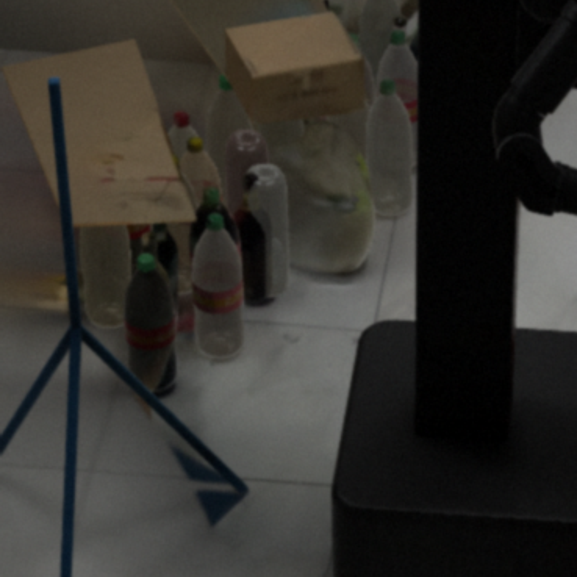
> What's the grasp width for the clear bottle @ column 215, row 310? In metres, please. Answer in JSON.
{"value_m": 0.10}
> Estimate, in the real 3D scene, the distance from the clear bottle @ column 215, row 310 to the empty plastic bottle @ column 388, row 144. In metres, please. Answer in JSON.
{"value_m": 0.64}
